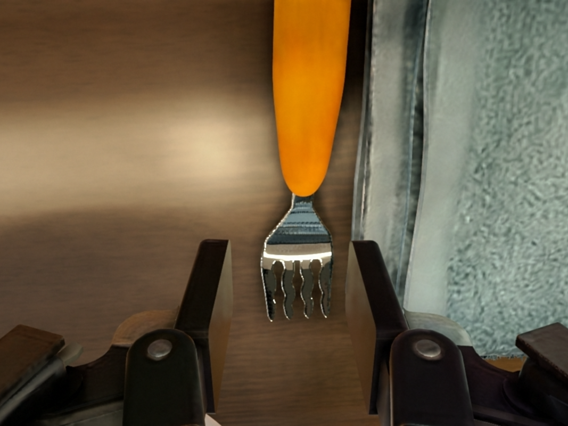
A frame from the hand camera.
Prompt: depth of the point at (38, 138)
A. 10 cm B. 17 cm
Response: B

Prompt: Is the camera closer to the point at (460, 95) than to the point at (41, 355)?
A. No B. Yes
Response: A

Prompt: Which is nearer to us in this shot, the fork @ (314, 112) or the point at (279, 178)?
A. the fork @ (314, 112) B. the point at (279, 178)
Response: A

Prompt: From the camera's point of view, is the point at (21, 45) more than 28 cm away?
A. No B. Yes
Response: A

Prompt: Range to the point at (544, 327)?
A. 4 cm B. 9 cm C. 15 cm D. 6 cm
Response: B

